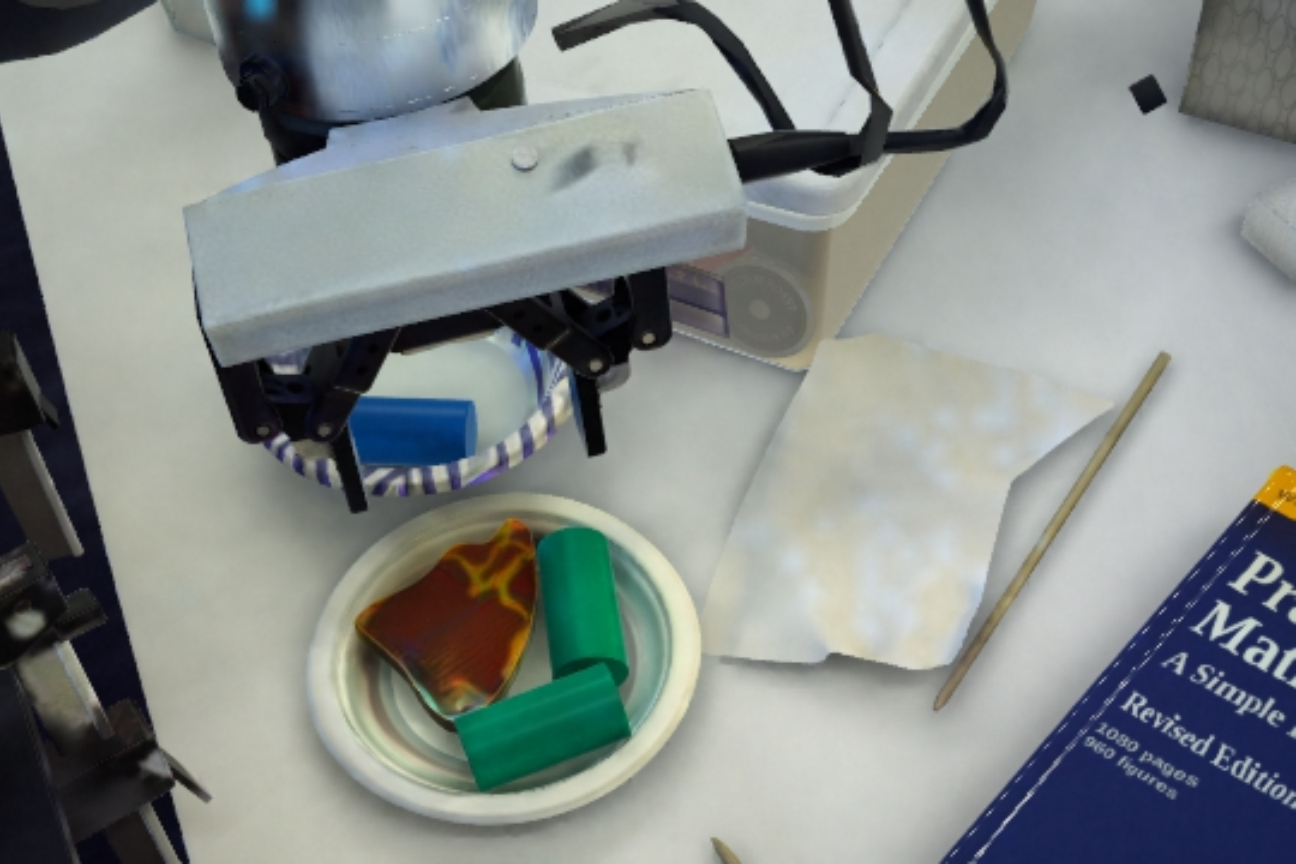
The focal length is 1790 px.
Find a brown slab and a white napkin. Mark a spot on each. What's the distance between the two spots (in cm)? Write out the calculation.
Brown slab: at (428, 642), depth ≈ 69.3 cm
White napkin: at (848, 481), depth ≈ 74.2 cm
Difference in the image plane ≈ 18.2 cm
Depth difference = 74.2 − 69.3 = 4.9 cm
Total distance = √(difference in the image plane² + depth difference²) = √(18.2² + 4.9²) = 18.8 cm
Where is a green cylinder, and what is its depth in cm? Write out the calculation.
Pixel: (546, 730)
Edge pixels: (468, 755), (621, 698)
Apparent size = √((621 − 468)² + (755 − 698)²) = 163 px
True size ≈ 5.9 cm
Depth = focal length × true size ÷ apparent size = 1790 × 5.9 ÷ 163 = 64.8 cm
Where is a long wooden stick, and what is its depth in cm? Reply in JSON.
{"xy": [1155, 366], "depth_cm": 76.6}
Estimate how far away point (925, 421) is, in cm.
75.8
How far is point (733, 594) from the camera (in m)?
0.714
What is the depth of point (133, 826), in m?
0.614
